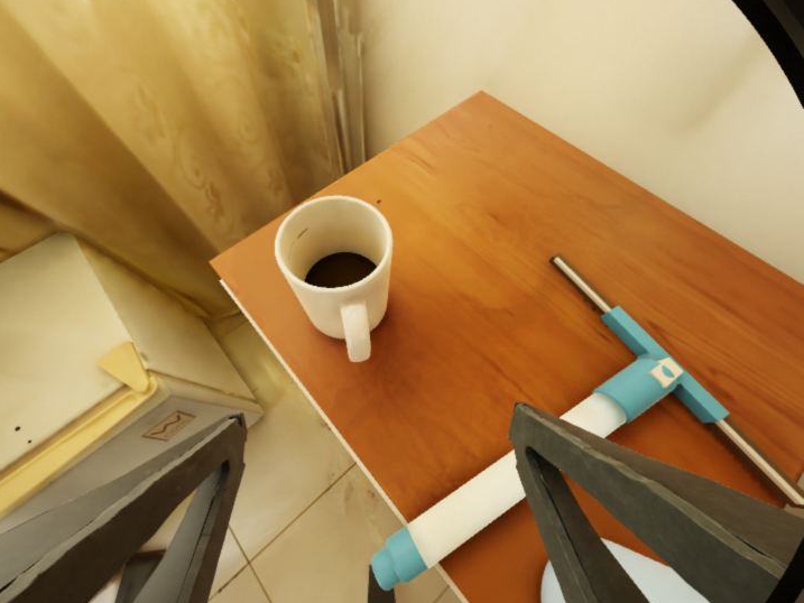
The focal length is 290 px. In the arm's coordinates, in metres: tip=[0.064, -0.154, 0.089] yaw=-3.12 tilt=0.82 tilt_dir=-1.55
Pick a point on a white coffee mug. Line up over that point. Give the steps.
White coffee mug: at (330, 241)
Going straight down, the gripper lands at: (376, 431)
Gap right in the image ≈ -0.035 m
Gap up in the image ≈ 0.157 m
Image right, in the arm's axes = (cos(yaw), sin(yaw)) = (cos(-3.12), sin(-3.12)) = (-1.000, -0.022)
Image up, in the arm's axes = (-sin(yaw), cos(yaw)) = (0.022, -1.000)
Move = gap right × image right + gap up × image up = -0.035 × (-1.000, -0.022) + 0.157 × (0.022, -1.000) = (0.038, -0.156) m
Target = tip + move = (0.064, -0.154) + (0.038, -0.156) = (0.102, -0.310) m
Distance to move = √(0.038² + (-0.156)²) = 0.161 m
Lined up before moving (within 0.02 m)? 0.161 ≥ 0.02, so no
